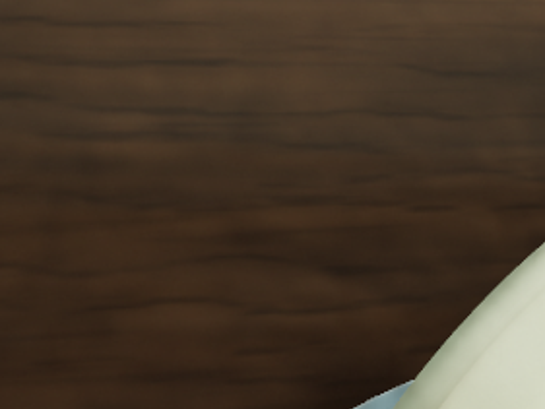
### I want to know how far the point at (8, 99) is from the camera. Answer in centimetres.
18.7 centimetres

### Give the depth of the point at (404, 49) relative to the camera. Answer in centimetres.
20.6 centimetres

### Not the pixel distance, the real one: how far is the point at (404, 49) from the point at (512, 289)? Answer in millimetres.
134 millimetres

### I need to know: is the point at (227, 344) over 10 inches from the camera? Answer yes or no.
no

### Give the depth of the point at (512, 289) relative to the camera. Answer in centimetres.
7.7 centimetres

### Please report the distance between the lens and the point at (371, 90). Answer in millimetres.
202 millimetres

